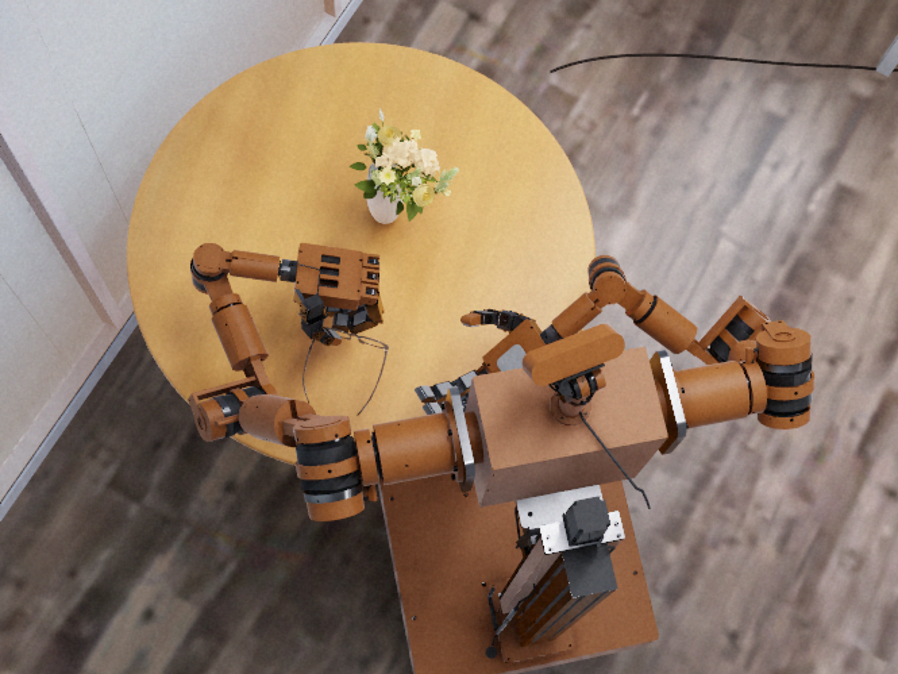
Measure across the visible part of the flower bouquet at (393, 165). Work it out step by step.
Actual size ≈ 21.8 cm
Edge pixels: (356, 145), (449, 195)
Apparent size = √((449 − 356)² + (195 − 145)²) = 106 px
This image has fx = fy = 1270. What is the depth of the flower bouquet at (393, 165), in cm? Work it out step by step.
Distance = focal length × actual size ÷ apparent size = 1270 × 21.8 ÷ 106 = 261.2 cm
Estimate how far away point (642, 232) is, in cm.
364.1
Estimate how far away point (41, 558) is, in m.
3.206
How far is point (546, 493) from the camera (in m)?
2.311
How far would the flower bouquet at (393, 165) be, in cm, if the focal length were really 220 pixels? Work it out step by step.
Distance = focal length × actual size ÷ apparent size = 220 × 21.8 ÷ 106 = 45.2 cm
